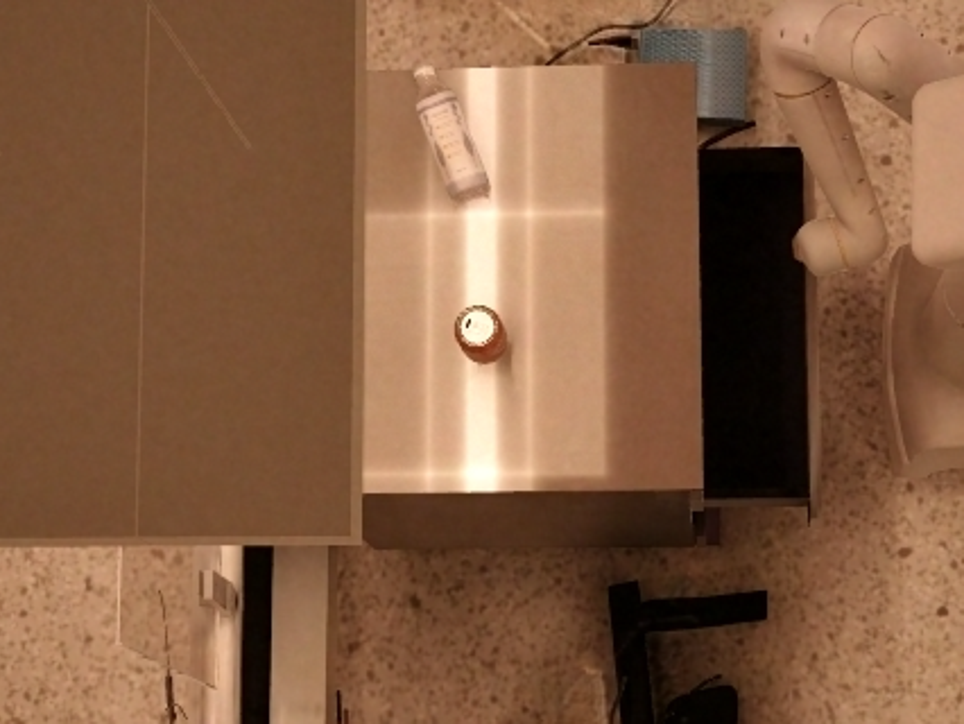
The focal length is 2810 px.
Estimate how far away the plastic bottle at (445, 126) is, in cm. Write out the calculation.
Real size ≈ 19.1 cm
Opposite edges: (425, 72), (473, 199)
Apparent size = √((473 − 425)² + (199 − 72)²) = 136 px
Depth = focal length × real size ÷ apparent size = 2810 × 19.1 ÷ 136 = 394.6 cm
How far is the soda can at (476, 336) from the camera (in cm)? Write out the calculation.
Real size ≈ 6.5 cm
Opposite edges: (459, 345), (502, 324)
Apparent size = √((502 − 459)² + (345 − 324)²) = 48 px
Depth = focal length × real size ÷ apparent size = 2810 × 6.5 ÷ 48 = 380.5 cm
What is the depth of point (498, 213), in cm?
396.6
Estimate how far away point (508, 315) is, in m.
3.939
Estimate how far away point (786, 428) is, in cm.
435.1
